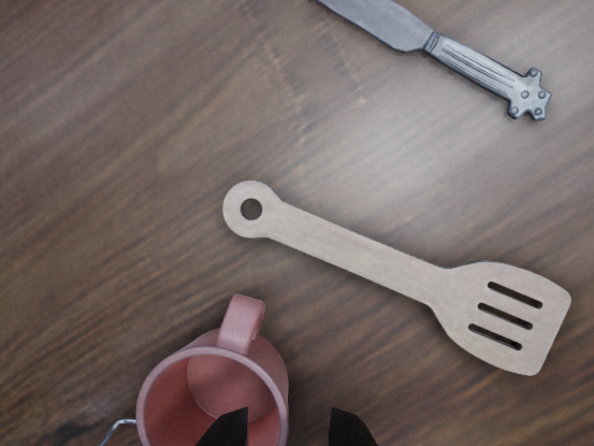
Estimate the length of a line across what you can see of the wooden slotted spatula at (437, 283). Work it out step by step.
Real size ≈ 15.2 cm
Endpoints: (231, 188), (555, 338)
Apparent size = √((555 - 231)² + (338 - 188)²) = 357 px
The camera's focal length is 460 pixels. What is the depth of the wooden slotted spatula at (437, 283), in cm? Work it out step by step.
Distance from the camera = focal length · real size / apparent size = 460 · 15.2 / 357 = 19.6 cm
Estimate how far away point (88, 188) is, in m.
0.210
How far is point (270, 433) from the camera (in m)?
0.193
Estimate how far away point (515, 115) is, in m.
0.186
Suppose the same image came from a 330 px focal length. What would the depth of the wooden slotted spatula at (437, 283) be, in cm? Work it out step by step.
Distance from the camera = focal length · real size / apparent size = 330 · 15.2 / 357 = 14.1 cm
